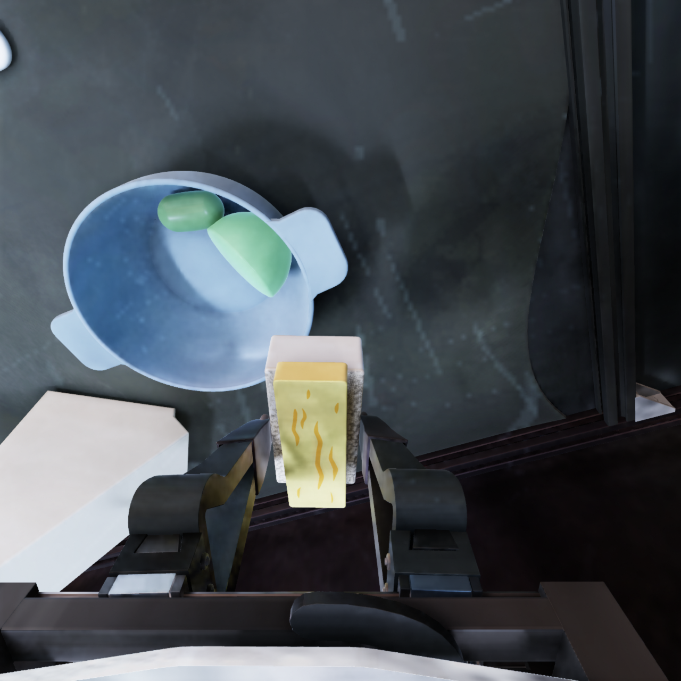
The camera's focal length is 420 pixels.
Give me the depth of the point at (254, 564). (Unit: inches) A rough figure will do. 15 inches.
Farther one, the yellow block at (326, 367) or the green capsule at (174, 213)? The green capsule.
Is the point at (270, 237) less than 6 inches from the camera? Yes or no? No.
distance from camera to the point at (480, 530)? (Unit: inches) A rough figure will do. 13 inches.
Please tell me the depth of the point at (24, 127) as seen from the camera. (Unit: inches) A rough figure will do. 8 inches.
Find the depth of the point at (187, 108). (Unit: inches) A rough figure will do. 8 inches.
